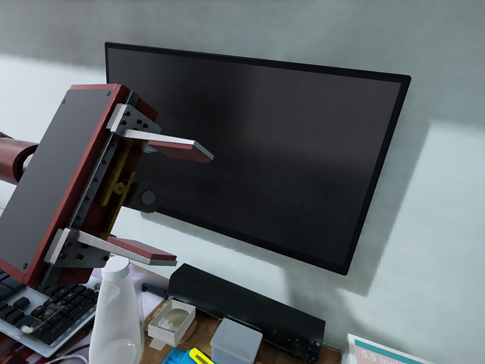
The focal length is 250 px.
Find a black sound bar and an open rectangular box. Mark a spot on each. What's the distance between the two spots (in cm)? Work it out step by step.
Black sound bar: at (258, 316), depth ≈ 42.7 cm
Open rectangular box: at (175, 326), depth ≈ 41.8 cm
Gap in the image plane ≈ 14.3 cm
Depth gap = 42.7 - 41.8 = 0.9 cm
Total distance = √(gap in the image plane² + depth gap²) = √(14.3² + 0.9²) = 14.3 cm
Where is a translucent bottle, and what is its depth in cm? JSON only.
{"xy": [118, 299], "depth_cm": 31.6}
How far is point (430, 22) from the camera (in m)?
0.314
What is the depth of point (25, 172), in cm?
20.9
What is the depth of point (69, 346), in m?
0.390
